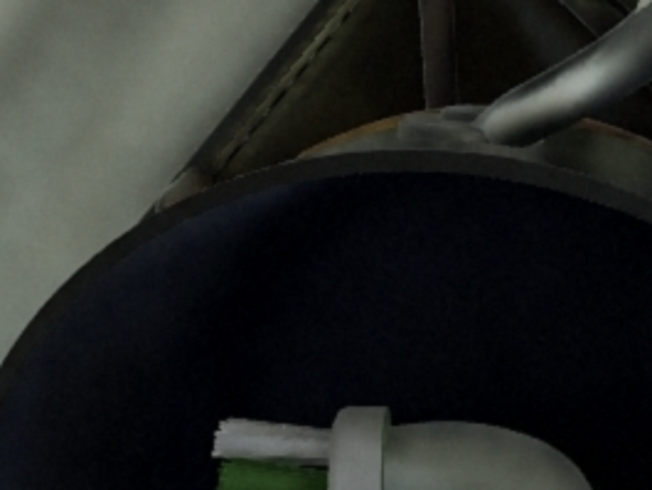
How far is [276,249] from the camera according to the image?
0.233 m

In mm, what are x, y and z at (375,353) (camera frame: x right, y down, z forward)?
(12, 25, 235)

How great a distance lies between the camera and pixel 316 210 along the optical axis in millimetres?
227

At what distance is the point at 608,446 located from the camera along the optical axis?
0.222 meters

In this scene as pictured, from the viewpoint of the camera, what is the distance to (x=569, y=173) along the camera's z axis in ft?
0.424

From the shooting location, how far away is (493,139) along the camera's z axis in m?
0.145

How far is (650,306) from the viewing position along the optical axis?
0.212 m

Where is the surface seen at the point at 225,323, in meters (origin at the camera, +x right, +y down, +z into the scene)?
(-0.023, 0.018, 0.240)

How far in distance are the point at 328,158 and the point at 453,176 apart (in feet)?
0.274

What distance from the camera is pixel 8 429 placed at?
0.570 ft

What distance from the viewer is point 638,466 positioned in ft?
0.724

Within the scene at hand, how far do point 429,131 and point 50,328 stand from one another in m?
0.065

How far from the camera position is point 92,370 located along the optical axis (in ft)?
0.636

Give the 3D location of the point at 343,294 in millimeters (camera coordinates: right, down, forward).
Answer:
(4, 11, 234)

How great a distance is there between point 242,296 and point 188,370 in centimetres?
2.1
